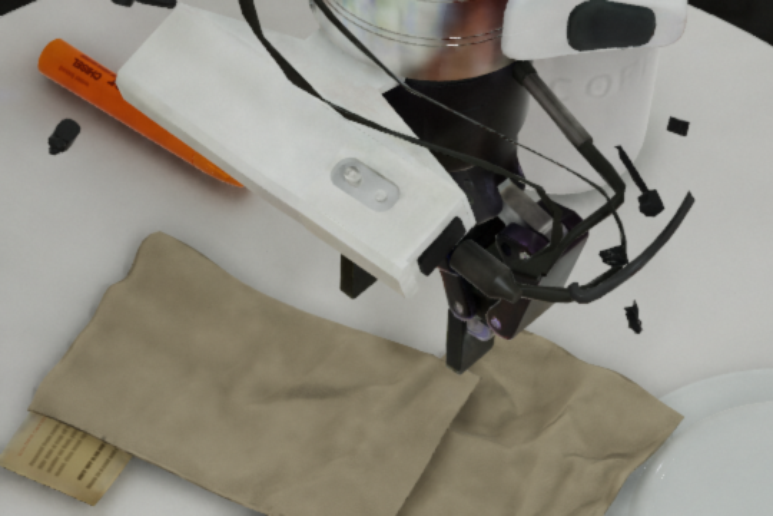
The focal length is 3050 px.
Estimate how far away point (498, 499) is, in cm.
127.8
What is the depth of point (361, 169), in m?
1.022
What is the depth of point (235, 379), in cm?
132.1
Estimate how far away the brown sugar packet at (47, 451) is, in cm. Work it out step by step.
Actual size ≈ 4.9 cm
Edge pixels: (12, 436), (114, 481)
Size in pixels = √((114 - 12)² + (481 - 436)²) = 111 px
Depth = focal length · actual size / size in pixels = 3050 · 4.9 / 111 = 134.6 cm
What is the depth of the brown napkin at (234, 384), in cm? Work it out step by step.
Actual size ≈ 16.4 cm
Edge pixels: (91, 319), (423, 470)
Size in pixels = √((423 - 91)² + (470 - 319)²) = 365 px
Depth = focal length · actual size / size in pixels = 3050 · 16.4 / 365 = 137.0 cm
